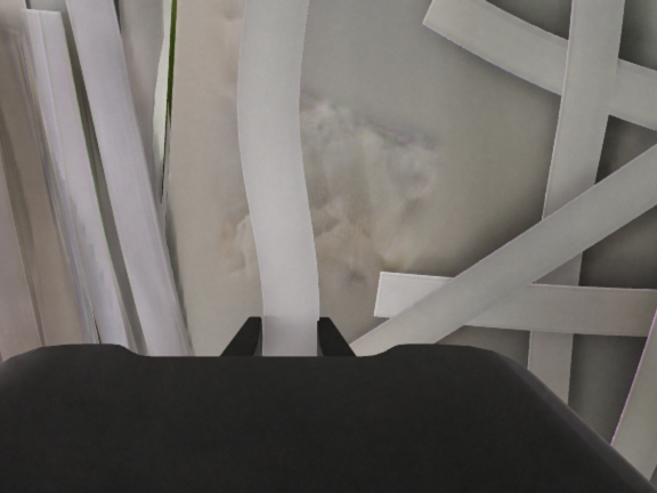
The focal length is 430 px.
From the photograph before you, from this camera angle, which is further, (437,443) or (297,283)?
(297,283)

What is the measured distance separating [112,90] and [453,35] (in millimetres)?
139

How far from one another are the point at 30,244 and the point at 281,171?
0.122 m

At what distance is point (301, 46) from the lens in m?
0.128

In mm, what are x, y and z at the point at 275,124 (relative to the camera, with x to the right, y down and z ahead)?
(-16, -36, 130)

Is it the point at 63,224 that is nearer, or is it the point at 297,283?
the point at 297,283

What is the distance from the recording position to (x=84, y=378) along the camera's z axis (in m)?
0.026

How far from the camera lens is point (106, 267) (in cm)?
18.3

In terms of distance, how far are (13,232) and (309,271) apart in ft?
0.429

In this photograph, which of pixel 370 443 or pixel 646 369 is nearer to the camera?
pixel 370 443

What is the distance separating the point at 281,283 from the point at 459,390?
11.2cm

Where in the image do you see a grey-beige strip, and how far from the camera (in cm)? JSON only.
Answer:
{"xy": [5, 65], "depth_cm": 16.9}

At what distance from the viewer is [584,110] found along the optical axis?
0.577 ft

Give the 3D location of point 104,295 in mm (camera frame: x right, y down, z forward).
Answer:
(-100, 22, 186)

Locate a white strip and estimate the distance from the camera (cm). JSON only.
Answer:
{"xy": [290, 323], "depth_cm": 13.7}

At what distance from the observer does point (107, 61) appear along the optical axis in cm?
17.2

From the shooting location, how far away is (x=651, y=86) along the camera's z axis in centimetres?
17.4

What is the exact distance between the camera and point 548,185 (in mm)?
183

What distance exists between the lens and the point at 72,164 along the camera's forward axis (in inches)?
6.91
